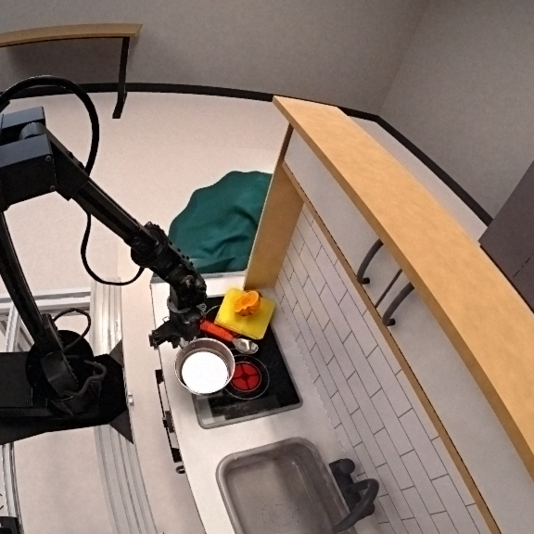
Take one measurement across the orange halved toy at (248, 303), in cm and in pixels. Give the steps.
Real size ≈ 5.8 cm
Opposite edges: (234, 311), (260, 298)
Size in pixels = sqrt((260 - 234)^2 + (311 - 298)^2) = 29 px
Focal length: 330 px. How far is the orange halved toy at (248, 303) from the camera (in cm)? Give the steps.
Depth = focal length * real size / size in pixels = 330 * 5.8 / 29 = 66.0 cm
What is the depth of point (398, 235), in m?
0.252
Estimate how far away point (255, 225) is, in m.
1.552
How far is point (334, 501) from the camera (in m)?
0.442
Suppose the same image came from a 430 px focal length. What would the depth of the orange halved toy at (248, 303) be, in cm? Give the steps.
Depth = focal length * real size / size in pixels = 430 * 5.8 / 29 = 86.0 cm
